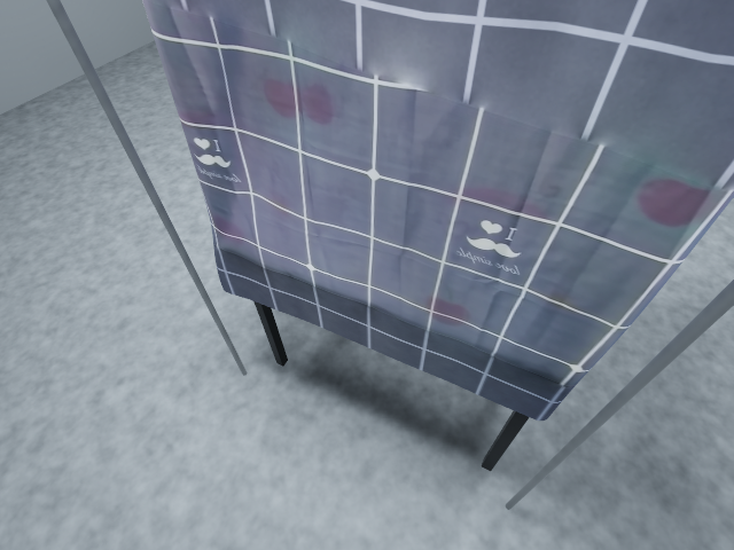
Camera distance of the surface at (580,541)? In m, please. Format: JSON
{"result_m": 1.34}

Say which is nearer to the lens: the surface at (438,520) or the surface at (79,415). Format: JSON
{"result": "surface at (438,520)"}

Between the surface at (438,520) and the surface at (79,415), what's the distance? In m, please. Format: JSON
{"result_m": 1.41}

